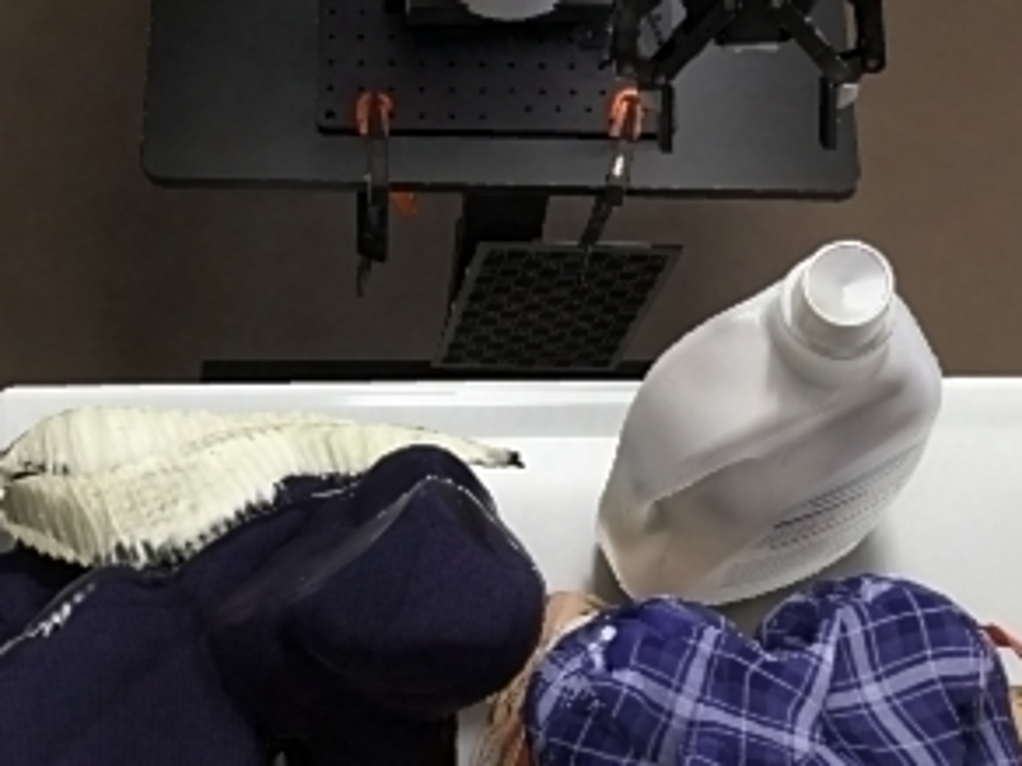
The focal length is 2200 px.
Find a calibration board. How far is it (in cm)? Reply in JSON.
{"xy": [519, 313], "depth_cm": 218.7}
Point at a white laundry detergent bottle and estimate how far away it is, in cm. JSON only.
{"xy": [792, 473], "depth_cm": 111.3}
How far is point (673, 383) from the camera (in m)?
1.091
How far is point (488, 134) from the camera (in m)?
1.834
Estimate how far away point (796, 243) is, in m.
2.681
